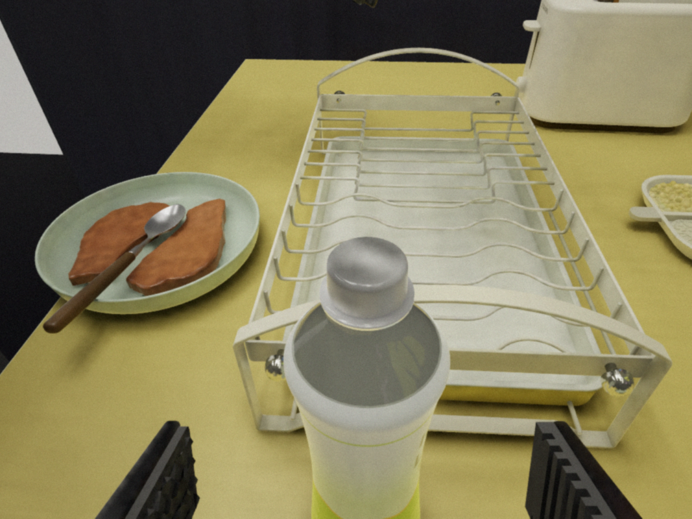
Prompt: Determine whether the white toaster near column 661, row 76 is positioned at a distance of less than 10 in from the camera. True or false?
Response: false

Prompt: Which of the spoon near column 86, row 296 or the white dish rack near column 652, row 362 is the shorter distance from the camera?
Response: white dish rack

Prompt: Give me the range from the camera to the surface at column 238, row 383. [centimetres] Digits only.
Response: 35.2

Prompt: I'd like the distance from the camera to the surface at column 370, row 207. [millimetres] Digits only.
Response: 510

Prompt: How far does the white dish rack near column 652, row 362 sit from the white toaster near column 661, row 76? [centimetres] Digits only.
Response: 50.6

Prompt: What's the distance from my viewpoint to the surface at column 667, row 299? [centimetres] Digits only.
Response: 40.5

